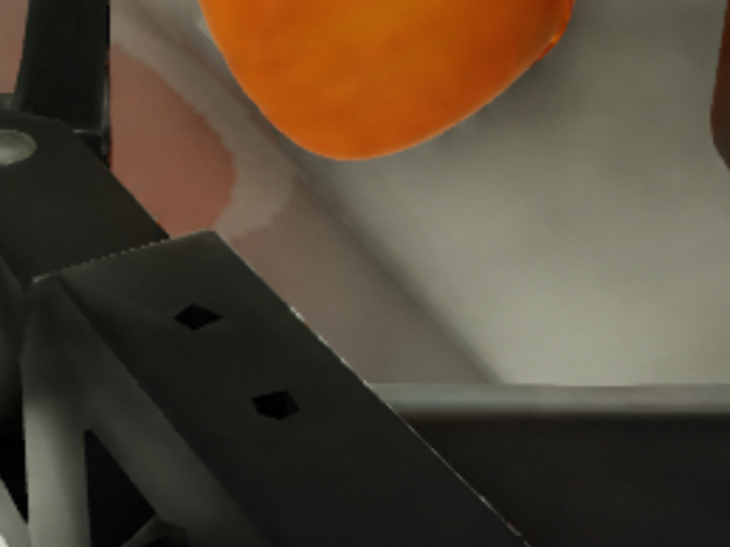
[INFO] the surface at column 491, row 289 lateral offset from the fingertips: Right by 1 in
[INFO] Wrist-cam up/down from the tool axis toward the surface at column 587, row 49: Down
[INFO] left or right from the jaws to the surface at column 587, row 49: Right
